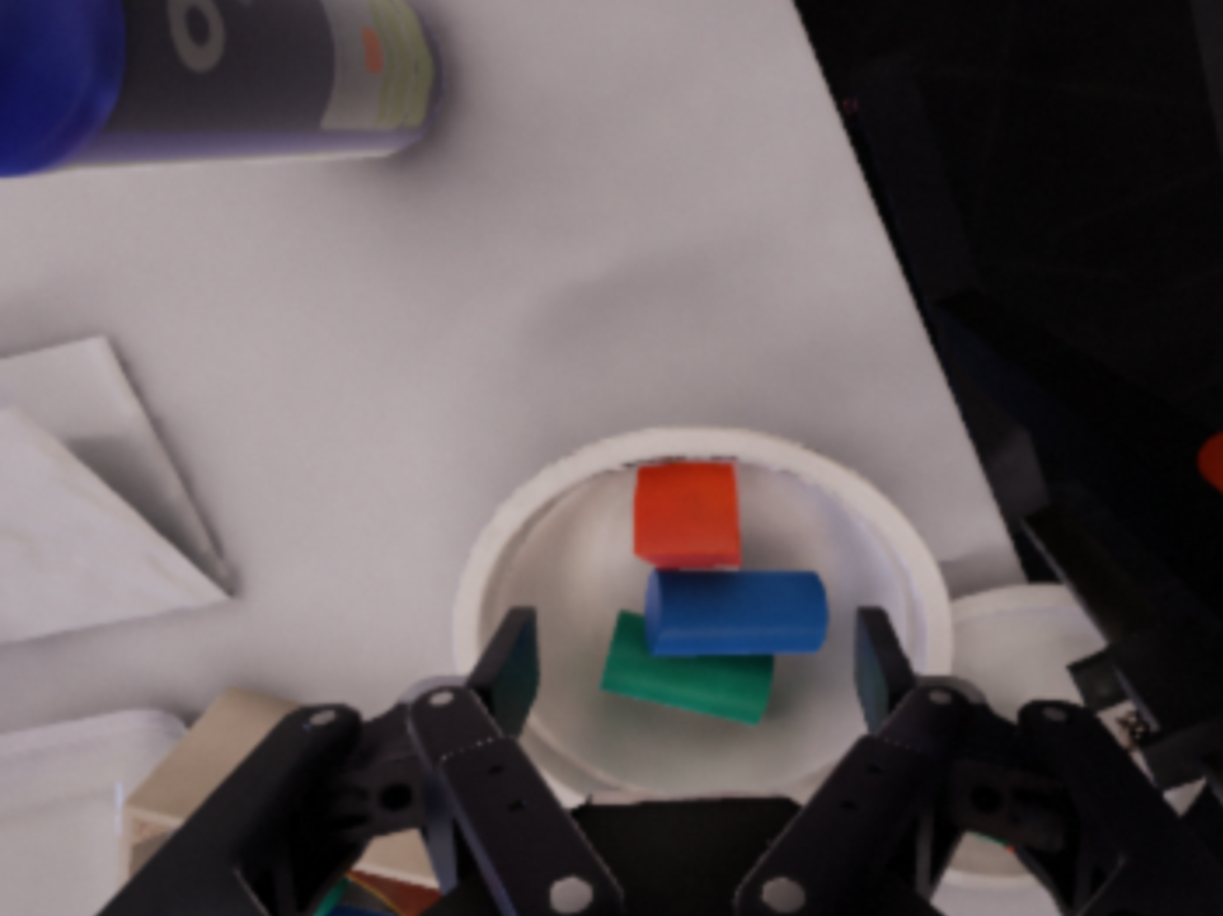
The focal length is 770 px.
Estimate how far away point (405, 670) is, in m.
0.316
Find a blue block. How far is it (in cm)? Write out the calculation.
Location: (803, 621)
Edges: (644, 611), (828, 611)
Size in the image = 828 - 644 = 184 px
True size ~ 6.3 cm
Distance from the camera = focal length * true size / size in the image = 770 * 6.3 / 184 = 26.4 cm
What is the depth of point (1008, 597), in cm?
27.8
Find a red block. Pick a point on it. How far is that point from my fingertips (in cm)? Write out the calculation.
Where the fingertips would meet: pixel (699, 631), depth ~ 19.3 cm
Red block: pixel (670, 503), depth ~ 21.5 cm
Ahead = object depth - fingertip depth = 21.5 - 19.3 = 2.2 cm
Right of the fingertips ~ -0.9 cm
Down from the fingertips ~ -3.0 cm
Straight-line distance = sqrt(ahead**2 + right**2 + down**2) = sqrt(2.2**2 + (-0.9)**2 + (-3.0)**2) = 3.8 cm
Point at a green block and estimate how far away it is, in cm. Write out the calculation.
Location: (691, 684)
Edges: (609, 649), (769, 689)
Size in the image = sqrt((769 - 609)**2 + (689 - 649)**2) = 165 px
True size ~ 5.8 cm
Distance from the camera = focal length * true size / size in the image = 770 * 5.8 / 165 = 27.1 cm
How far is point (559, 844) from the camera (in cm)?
9.8
